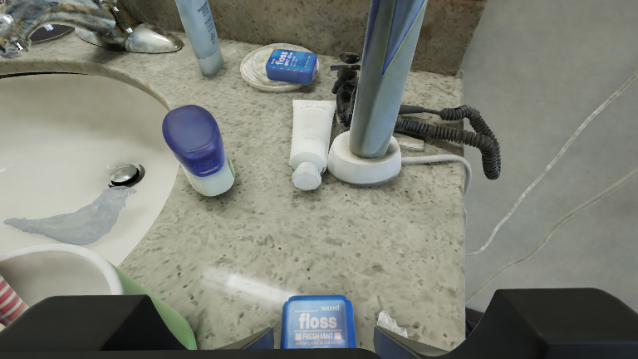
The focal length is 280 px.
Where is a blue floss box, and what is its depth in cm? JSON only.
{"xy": [306, 68], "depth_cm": 29.4}
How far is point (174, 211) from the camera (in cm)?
21.6
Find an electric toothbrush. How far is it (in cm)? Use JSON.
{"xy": [399, 30], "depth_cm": 14.2}
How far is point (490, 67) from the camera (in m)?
0.326
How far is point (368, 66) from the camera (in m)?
0.161
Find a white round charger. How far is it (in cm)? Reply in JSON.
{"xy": [354, 172], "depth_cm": 21.8}
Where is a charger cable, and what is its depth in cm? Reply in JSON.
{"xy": [614, 95], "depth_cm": 25.0}
